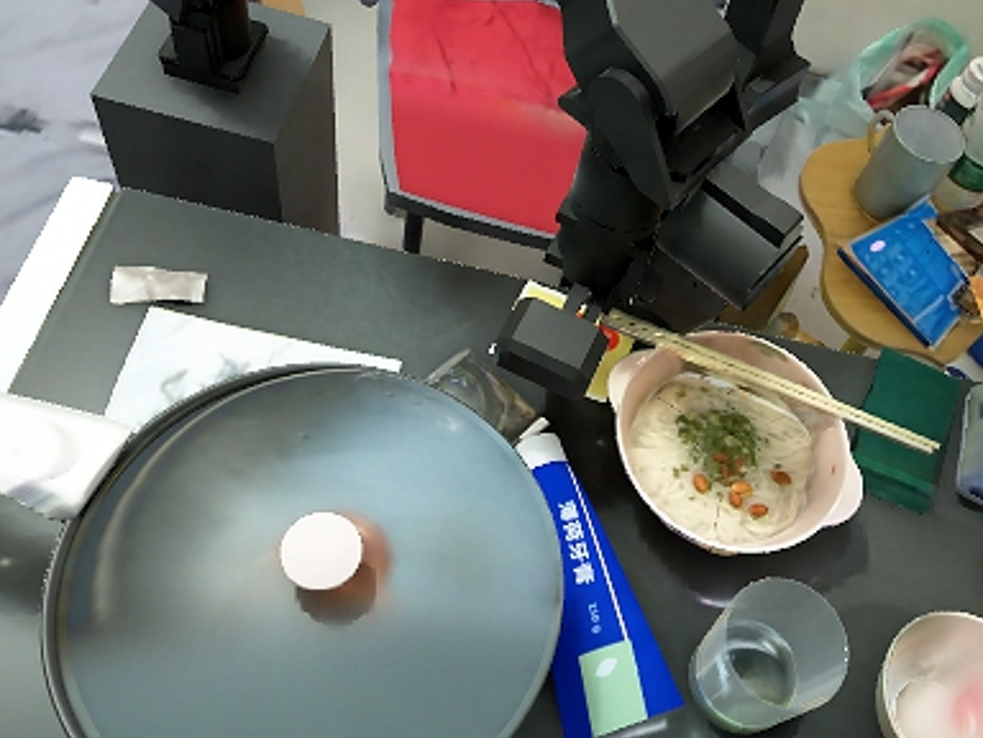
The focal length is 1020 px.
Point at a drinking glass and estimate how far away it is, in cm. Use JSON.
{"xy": [792, 626], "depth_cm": 61.9}
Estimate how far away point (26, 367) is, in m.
0.652
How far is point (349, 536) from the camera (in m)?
0.478
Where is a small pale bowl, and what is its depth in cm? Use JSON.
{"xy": [963, 726], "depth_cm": 65.4}
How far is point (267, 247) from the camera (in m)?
0.734
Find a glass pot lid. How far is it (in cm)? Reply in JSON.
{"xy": [298, 567], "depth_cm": 46.6}
